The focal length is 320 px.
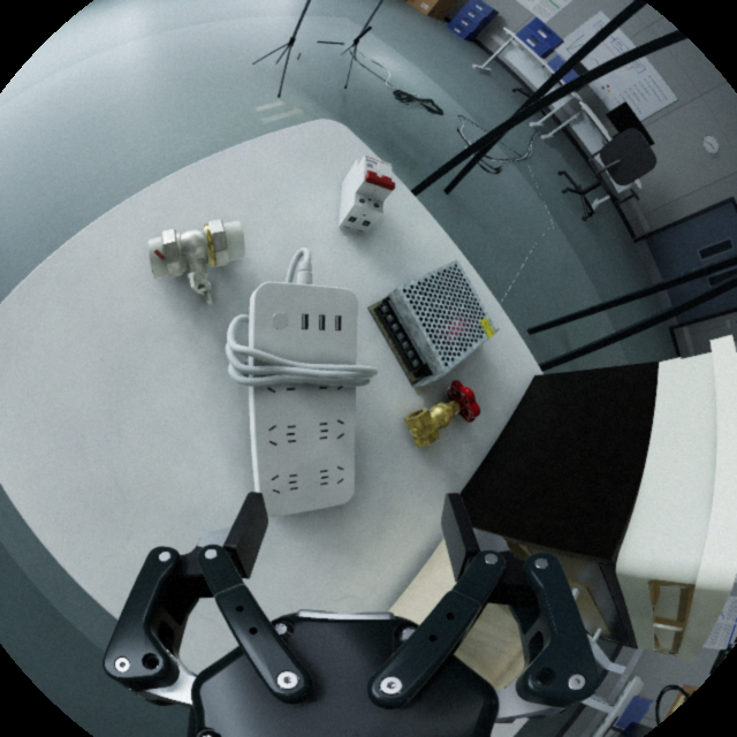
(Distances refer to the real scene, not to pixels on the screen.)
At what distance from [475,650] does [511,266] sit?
1.856m

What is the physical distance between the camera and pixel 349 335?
0.252m

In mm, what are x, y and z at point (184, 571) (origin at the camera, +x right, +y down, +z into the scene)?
(-67, 75, 86)

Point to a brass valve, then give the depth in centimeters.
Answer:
(426, 432), 31.0 centimeters

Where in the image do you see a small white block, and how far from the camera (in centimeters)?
[374, 180], 27.7 centimeters

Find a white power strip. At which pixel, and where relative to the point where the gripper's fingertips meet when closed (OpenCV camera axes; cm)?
(293, 468), offset (-5.2, 1.6, 8.6)

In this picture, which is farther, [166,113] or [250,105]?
[250,105]

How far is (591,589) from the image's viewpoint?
19.5cm

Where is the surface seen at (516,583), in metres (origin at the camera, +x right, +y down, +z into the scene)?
(0.051, 0.075, 0.084)

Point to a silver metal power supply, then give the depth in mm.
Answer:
(437, 325), 321 mm

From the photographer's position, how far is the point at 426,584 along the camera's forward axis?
10.66 inches

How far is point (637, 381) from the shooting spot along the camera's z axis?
0.914 feet

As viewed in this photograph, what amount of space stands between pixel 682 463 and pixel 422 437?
0.252 metres

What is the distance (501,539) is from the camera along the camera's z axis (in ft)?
0.345

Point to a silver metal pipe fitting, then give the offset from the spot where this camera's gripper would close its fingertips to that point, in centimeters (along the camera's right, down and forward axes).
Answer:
[195, 245], offset (-13.9, -16.6, 7.6)

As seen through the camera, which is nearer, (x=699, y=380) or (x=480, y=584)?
(x=480, y=584)

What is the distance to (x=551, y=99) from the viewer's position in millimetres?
646

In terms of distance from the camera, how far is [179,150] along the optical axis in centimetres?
95.3

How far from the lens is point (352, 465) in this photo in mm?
263

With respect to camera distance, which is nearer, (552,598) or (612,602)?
(552,598)

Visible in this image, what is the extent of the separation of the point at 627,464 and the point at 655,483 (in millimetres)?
39

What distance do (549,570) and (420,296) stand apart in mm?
278
